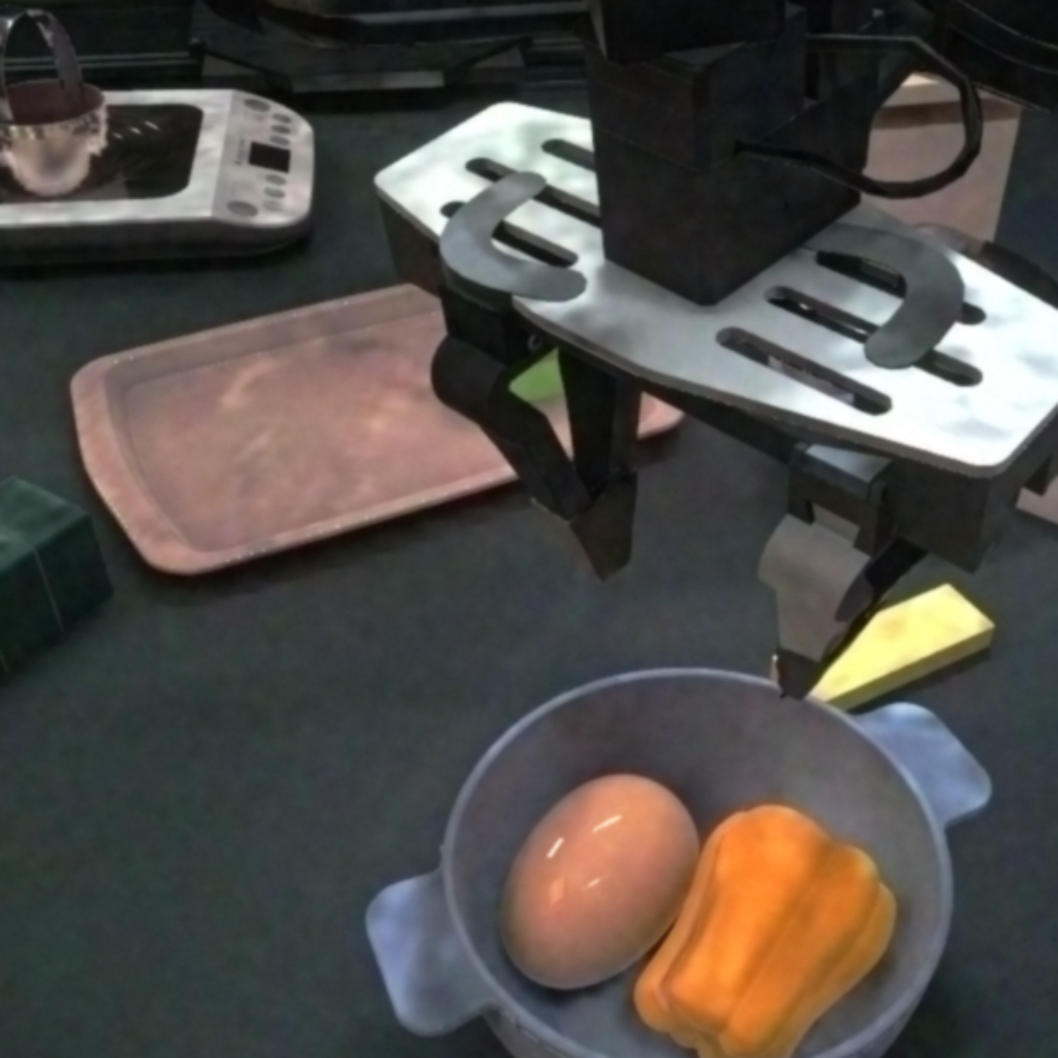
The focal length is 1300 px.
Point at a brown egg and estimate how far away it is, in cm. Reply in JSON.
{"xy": [612, 864], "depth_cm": 31.4}
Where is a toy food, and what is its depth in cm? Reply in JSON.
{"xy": [717, 993], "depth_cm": 29.6}
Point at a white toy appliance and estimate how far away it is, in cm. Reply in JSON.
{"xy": [218, 170], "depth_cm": 62.2}
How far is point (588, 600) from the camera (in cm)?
45.0
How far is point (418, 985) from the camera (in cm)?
27.7
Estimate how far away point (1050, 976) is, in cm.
34.6
